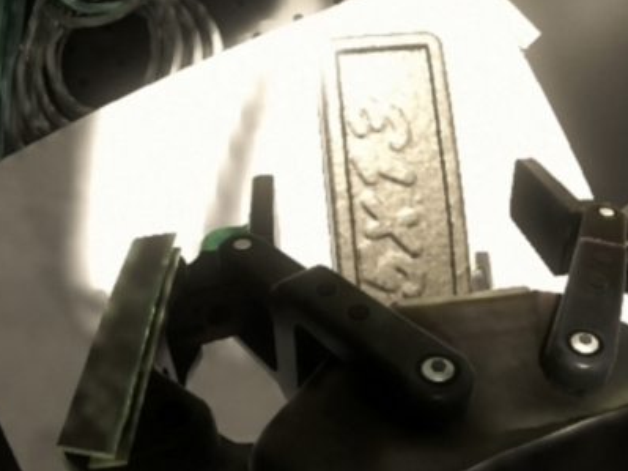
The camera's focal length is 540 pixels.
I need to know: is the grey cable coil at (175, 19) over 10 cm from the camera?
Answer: yes
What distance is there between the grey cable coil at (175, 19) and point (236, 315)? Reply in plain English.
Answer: ~18.9 cm
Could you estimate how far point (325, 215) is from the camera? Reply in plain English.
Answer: Looks like 22.7 cm.
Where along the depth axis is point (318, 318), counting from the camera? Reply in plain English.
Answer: The depth is 9.2 cm.
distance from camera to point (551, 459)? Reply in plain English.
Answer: Close to 4.4 cm.
